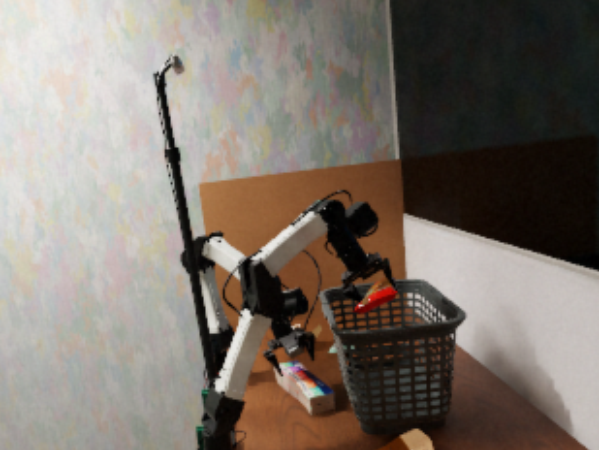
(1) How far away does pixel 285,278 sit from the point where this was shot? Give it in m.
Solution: 2.25 m.
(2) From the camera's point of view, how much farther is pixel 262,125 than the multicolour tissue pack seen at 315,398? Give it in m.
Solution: 0.82 m.
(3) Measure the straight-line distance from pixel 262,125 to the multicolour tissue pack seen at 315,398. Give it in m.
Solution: 1.19 m.
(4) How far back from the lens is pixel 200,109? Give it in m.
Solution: 2.19 m.
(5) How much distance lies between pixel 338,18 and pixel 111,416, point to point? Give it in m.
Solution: 1.86 m.
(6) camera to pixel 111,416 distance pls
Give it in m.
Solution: 2.26 m.
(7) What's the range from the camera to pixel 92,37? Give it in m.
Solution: 2.11 m.
